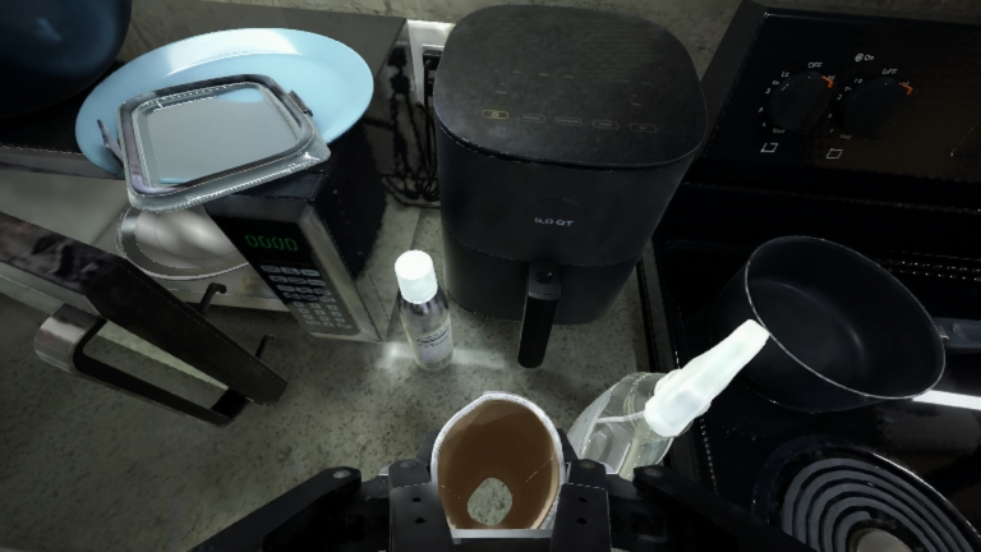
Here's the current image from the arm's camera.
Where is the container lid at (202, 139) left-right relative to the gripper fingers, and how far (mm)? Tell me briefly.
Something like 229 millimetres to the left.

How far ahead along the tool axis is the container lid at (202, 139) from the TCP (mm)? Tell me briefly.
116 millimetres more.

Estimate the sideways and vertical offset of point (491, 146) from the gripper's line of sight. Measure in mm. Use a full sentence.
Move 2 millimetres to the left and 193 millimetres up to align with point (491, 146).

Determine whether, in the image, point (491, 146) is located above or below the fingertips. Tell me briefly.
In the image, point (491, 146) is above the fingertips.

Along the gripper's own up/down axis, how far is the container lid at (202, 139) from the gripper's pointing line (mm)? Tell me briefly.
Approximately 192 millimetres up.

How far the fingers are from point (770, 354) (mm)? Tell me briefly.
363 millimetres away.

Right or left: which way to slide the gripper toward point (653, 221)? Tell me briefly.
Right.

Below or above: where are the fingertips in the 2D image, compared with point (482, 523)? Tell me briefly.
In the 2D image, the fingertips are above point (482, 523).

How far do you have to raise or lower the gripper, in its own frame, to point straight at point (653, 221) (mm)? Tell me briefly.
145 millimetres up.

